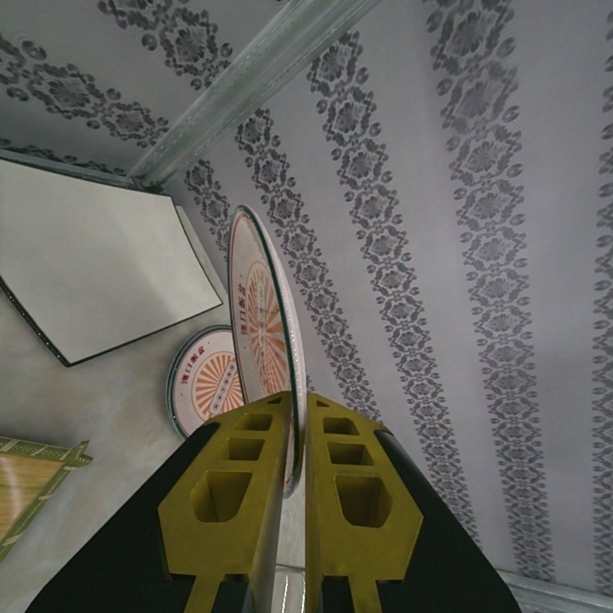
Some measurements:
1. Check whether the distance from the camera to the white patterned plate at [167, 391] is below 47 centimetres.
Yes
2. does the white square plate at [101, 283] sit further than 13 centimetres away from the lens
Yes
3. Would you say the surface at [495, 226] lies more than 50 centimetres from where the camera is?
No
4. please estimate depth for the silver wire dish rack at [294, 570]
Roughly is fine.
Roughly 28 centimetres from the viewpoint.
5. From the camera's viewpoint, is the surface at [445, 471] closer in than the surface at [437, 189]?
No
6. The white square plate at [101, 283] and the silver wire dish rack at [294, 570]: distance? Roughly is fine.
It's about 50 centimetres.
7. Distance of the surface at [48, 37] from the lens? Roughly is fine.
It's about 16 centimetres away.
